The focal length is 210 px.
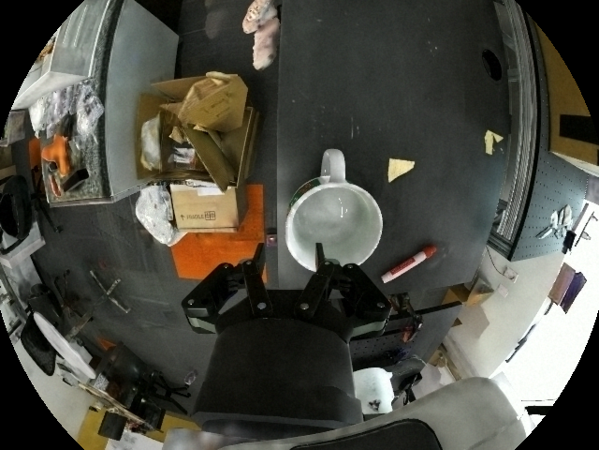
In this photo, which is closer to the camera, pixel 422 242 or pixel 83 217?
pixel 422 242

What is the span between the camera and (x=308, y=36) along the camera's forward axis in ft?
0.750

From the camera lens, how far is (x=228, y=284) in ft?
0.539

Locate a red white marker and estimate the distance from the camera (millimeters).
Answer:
(401, 270), 367 millimeters

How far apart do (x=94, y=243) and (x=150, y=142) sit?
4.156 ft

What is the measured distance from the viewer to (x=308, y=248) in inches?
12.11

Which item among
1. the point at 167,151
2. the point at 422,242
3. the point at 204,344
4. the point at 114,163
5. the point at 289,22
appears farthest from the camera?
the point at 204,344

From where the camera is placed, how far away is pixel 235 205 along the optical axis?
0.845m

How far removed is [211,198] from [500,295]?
1941 mm

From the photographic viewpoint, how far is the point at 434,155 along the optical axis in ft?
0.997

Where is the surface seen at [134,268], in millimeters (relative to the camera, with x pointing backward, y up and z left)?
(-1223, -319, 1210)

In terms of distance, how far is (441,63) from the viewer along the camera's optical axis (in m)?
0.239

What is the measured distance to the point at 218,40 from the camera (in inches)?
29.50

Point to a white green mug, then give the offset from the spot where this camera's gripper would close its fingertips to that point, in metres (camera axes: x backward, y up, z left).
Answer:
(348,217), offset (-0.108, 0.037, -0.086)

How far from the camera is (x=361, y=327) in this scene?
11.9cm

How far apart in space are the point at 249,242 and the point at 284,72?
101.3cm

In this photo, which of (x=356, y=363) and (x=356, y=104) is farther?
(x=356, y=363)

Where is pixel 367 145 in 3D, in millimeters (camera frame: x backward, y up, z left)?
(-298, 119, -102)

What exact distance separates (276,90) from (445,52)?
82.3cm
